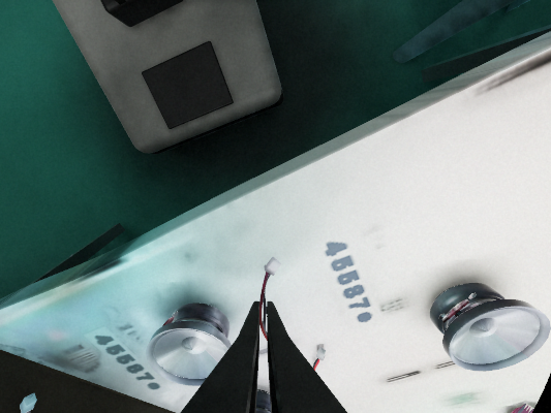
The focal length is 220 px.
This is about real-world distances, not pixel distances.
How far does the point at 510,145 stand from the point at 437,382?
19.5 cm

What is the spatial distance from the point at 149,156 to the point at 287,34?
0.65 metres

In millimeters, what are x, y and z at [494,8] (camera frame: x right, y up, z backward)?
(432, 395, -457)

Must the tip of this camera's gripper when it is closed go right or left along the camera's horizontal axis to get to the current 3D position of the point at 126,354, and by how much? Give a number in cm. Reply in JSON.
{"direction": "left", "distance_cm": 11.4}

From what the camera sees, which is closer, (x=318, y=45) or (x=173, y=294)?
(x=173, y=294)

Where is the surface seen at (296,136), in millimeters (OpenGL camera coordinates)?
(72, 263, -811)

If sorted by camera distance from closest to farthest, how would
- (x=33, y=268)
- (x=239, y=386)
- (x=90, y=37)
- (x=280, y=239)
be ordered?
(x=239, y=386) → (x=280, y=239) → (x=90, y=37) → (x=33, y=268)

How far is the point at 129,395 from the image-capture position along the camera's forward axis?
188mm

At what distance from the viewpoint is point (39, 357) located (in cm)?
16.6

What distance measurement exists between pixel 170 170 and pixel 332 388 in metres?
0.85

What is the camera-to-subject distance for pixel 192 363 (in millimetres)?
144

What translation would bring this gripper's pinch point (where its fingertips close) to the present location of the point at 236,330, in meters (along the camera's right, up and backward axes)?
(-0.023, -0.035, -0.037)

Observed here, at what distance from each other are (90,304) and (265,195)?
0.496ft

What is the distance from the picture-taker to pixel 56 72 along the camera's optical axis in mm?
691

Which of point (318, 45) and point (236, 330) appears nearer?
point (236, 330)

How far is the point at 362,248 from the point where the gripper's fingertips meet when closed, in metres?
0.07

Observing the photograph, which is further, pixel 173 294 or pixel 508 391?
pixel 508 391

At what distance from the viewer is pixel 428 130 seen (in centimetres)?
11.4

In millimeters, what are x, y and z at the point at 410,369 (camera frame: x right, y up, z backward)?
(110, -133, -184)

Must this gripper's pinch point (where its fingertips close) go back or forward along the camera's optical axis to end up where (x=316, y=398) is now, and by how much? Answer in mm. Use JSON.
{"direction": "back", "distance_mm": 63}

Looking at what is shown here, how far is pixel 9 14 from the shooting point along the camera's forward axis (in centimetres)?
62.8

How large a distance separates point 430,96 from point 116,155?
0.99m

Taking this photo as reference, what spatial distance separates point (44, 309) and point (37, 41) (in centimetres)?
101.0

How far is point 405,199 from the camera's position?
12.8cm

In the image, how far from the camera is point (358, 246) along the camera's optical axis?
138 millimetres

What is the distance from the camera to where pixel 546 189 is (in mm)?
129

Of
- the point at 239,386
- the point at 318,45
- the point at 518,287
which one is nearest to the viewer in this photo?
the point at 239,386
